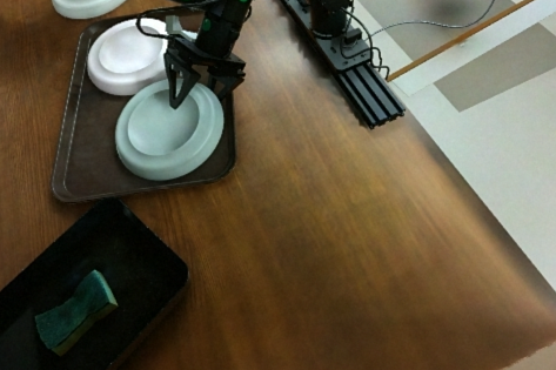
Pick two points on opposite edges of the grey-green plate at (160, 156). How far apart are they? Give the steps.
True size ≈ 17.7 cm
Opposite edges: (129, 169), (209, 89)
Apparent size = √((209 - 129)² + (169 - 89)²) = 113 px
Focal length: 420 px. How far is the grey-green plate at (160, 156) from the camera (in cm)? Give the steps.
Distance from the camera = focal length × true size / apparent size = 420 × 17.7 / 113 = 65.8 cm
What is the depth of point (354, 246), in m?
0.569
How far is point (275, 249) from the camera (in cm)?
57.7
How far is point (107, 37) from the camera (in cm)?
80.0
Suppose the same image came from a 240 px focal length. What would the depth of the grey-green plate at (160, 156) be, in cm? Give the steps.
Distance from the camera = focal length × true size / apparent size = 240 × 17.7 / 113 = 37.6 cm
